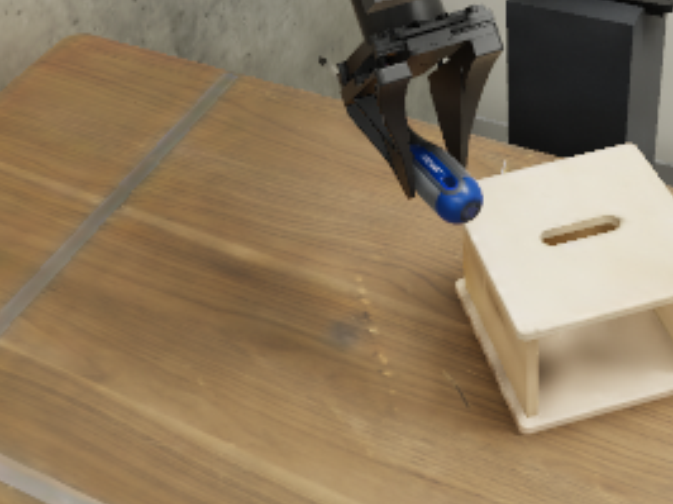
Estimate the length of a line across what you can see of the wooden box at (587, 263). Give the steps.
Real size ~ 18.4 cm
Edges: (560, 159), (626, 407)
Apparent size = sqrt((626 - 560)**2 + (407 - 159)**2) = 257 px
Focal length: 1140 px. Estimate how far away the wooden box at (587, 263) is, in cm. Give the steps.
Distance = focal length * real size / apparent size = 1140 * 18.4 / 257 = 81.6 cm
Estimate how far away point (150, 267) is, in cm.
98.8
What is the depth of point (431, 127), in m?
1.088
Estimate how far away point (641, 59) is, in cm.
125.0
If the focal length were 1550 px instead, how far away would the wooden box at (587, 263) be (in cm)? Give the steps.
Distance = focal length * real size / apparent size = 1550 * 18.4 / 257 = 111.0 cm
